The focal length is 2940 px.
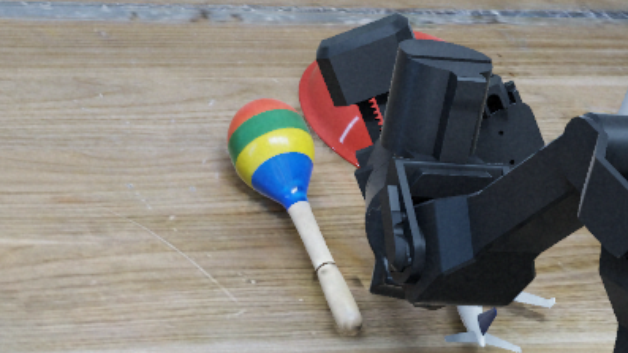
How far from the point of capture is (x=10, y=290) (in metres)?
1.854

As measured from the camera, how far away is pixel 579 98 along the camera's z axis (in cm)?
223.8

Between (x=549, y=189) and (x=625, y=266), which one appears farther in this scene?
(x=549, y=189)

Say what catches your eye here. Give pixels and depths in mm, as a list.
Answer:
- white toy airplane [483,320]: 1933 mm
- colorful maraca [261,162]: 1983 mm

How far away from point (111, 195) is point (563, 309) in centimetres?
32.2

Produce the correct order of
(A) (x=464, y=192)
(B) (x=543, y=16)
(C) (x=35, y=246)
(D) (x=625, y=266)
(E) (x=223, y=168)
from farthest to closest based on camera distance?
(B) (x=543, y=16) > (E) (x=223, y=168) > (C) (x=35, y=246) > (A) (x=464, y=192) > (D) (x=625, y=266)

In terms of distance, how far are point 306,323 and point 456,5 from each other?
0.448 meters

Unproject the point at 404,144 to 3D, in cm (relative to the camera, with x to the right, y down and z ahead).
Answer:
(5.3, -1.9, 172.9)

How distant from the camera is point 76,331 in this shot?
1.843 metres

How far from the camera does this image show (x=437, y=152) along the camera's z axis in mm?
1720

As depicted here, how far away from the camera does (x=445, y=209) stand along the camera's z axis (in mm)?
1669

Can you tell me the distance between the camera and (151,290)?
1.898 metres

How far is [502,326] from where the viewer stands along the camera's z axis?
198.4 centimetres

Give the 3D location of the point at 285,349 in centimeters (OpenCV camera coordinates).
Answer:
(-1.8, 11.1, 189.4)

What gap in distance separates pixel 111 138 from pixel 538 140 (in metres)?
0.334

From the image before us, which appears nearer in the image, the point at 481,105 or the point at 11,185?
the point at 481,105

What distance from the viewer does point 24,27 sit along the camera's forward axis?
2.084 m

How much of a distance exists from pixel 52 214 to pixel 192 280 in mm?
102
